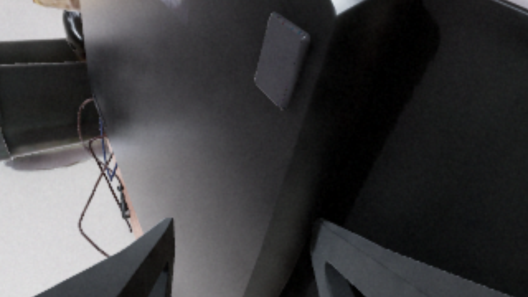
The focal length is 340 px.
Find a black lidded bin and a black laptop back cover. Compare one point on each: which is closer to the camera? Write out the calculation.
Black lidded bin: pixel (32, 124), depth ≈ 56.7 cm
Black laptop back cover: pixel (304, 2), depth ≈ 7.4 cm
Compare the depths: 7.4 < 56.7
Closer: black laptop back cover
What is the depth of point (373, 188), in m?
0.094
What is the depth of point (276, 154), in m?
0.093
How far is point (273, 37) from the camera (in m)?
0.082
